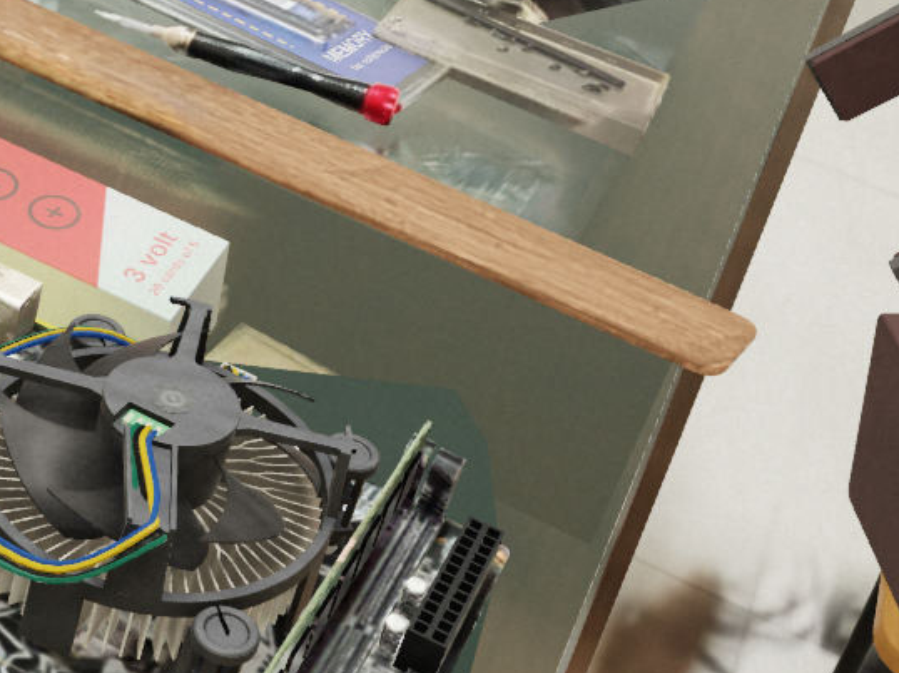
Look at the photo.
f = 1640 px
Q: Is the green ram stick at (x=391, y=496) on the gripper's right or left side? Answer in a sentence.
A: Relative to the gripper, the green ram stick at (x=391, y=496) is on the right.
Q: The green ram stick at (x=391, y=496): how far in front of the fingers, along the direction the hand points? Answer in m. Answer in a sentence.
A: To be level with the green ram stick at (x=391, y=496), the gripper must still advance 0.22 m.
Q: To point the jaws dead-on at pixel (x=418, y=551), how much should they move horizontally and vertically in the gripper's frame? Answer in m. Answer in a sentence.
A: The in-plane displacement from the gripper axis to pixel (x=418, y=551) amounts to 0.02 m to the right and 0.20 m down.
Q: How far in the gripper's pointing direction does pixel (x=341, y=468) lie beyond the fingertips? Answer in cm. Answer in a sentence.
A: The forward distance from the fingertips along the gripper's pointing direction to pixel (x=341, y=468) is 20 cm.
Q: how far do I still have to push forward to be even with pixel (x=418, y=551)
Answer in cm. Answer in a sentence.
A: Along the gripper's pointing direction, pixel (x=418, y=551) lies ahead of the fingertips by 22 cm.
